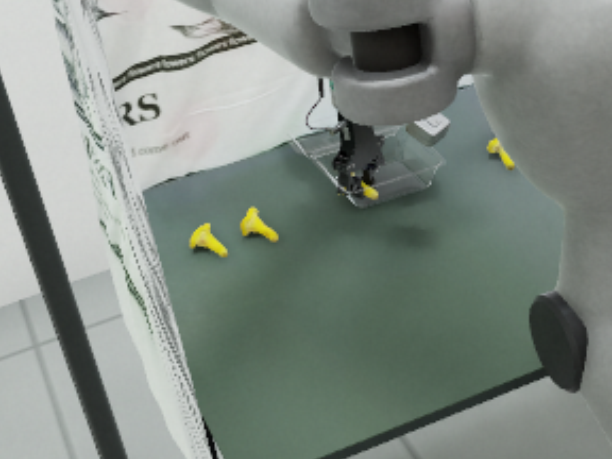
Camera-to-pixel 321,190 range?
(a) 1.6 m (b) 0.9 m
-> a
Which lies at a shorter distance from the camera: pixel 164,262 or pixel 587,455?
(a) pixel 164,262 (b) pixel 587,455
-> a
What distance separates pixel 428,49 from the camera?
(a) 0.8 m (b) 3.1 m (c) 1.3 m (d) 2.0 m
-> a
